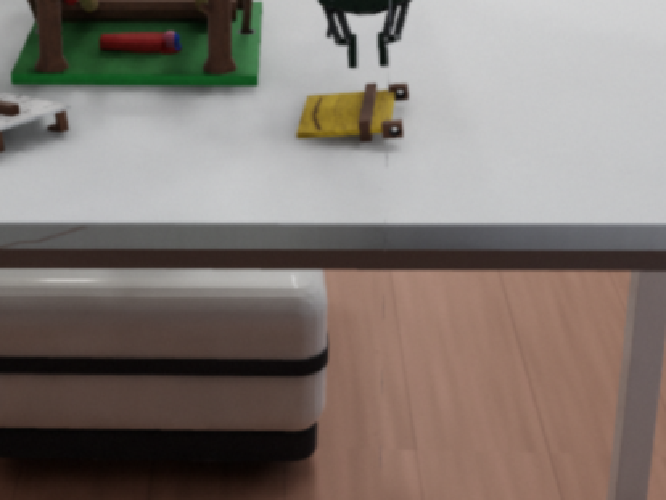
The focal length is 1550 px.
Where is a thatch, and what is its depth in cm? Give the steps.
Position in the image: (332, 121)
Edges: (302, 113), (392, 113)
Size in pixels = 392 - 302 = 90 px
Real size ≈ 8.6 cm
Distance = focal length × real size / size in pixels = 1550 × 8.6 / 90 = 148.1 cm
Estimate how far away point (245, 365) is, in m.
2.078
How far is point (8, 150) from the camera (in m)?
1.429
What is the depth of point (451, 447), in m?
2.222
